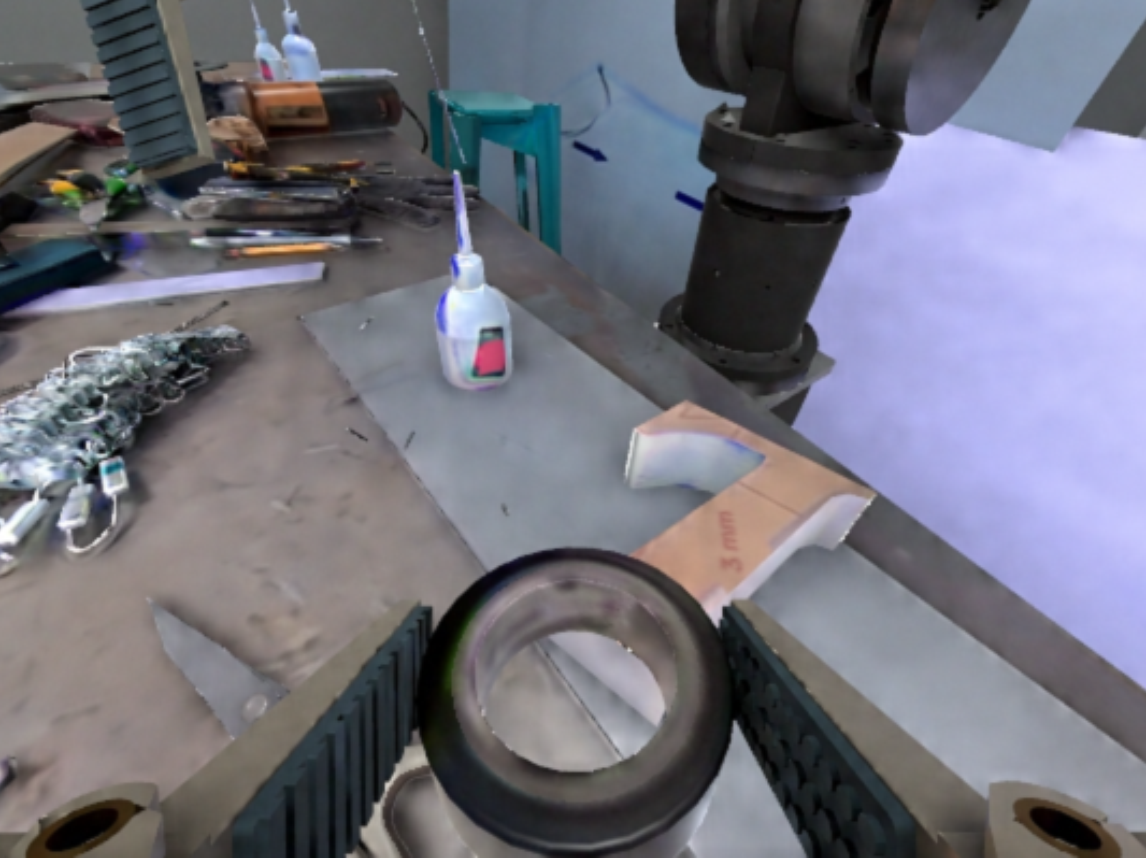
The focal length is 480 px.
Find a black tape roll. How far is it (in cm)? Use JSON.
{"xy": [579, 818], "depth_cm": 7.1}
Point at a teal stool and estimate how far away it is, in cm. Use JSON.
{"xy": [523, 138], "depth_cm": 123.3}
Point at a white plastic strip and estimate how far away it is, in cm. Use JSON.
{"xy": [125, 293], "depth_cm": 35.6}
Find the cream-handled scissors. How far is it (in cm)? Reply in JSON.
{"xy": [231, 691], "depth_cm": 16.6}
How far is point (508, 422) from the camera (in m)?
0.28
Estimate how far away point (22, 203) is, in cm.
45.6
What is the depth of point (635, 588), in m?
0.11
